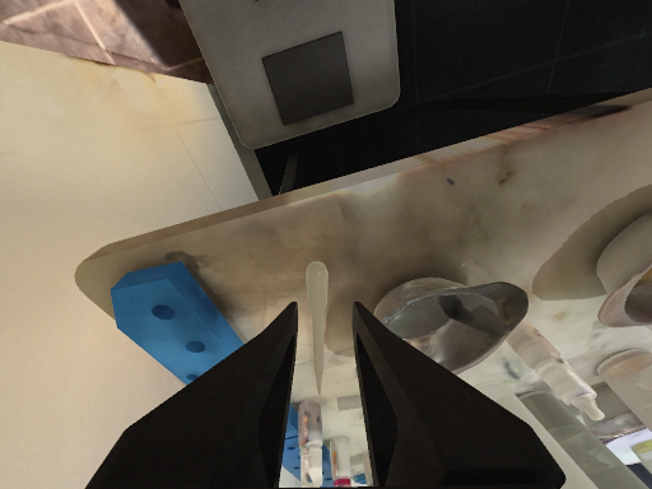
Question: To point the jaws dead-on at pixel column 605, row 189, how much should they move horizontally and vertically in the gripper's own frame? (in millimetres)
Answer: 156 mm to the right; 53 mm up

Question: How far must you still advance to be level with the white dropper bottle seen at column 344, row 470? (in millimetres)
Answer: Roughly 33 mm

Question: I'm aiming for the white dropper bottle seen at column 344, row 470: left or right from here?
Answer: Right

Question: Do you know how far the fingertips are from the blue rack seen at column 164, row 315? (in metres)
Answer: Roughly 0.093 m

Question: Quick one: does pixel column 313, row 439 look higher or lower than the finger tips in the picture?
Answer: Lower

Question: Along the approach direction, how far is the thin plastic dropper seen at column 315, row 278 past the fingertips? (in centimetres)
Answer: Roughly 1.6 cm

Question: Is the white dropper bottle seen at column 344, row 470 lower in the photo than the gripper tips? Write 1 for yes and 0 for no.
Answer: 1

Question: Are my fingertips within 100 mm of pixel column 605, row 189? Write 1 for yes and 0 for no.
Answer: 0

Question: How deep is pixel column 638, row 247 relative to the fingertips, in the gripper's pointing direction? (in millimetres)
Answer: Roughly 24 mm

